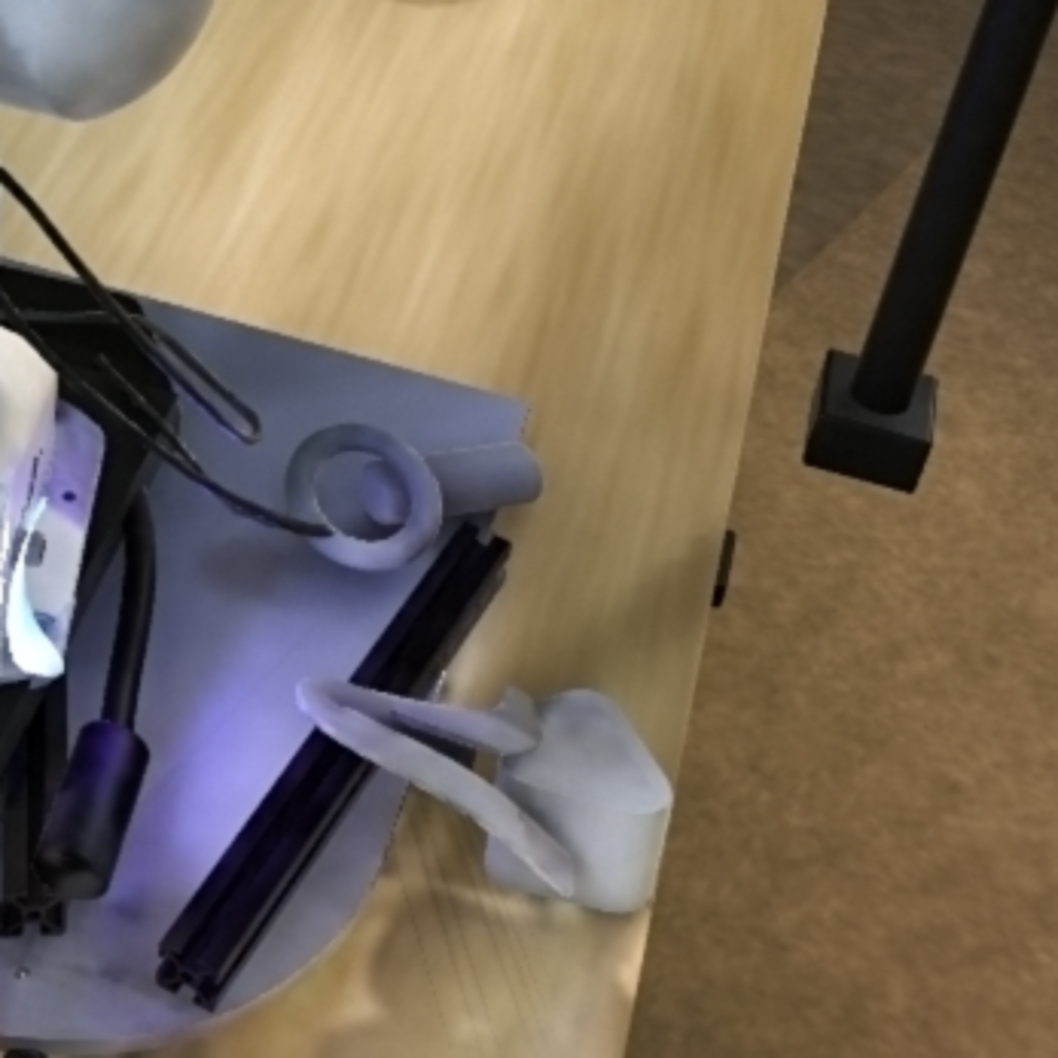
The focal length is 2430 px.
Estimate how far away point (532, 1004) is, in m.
0.947
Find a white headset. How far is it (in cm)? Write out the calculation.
Pixel: (565, 827)
Edges: (336, 740), (668, 816)
Size in pixels = √((668 - 336)² + (816 - 740)²) = 341 px
True size ≈ 13.3 cm
Depth = focal length · true size / size in pixels = 2430 · 13.3 / 341 = 94.8 cm
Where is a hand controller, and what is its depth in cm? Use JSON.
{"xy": [400, 474], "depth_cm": 110.9}
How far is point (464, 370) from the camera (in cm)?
125.1
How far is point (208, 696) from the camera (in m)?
1.026
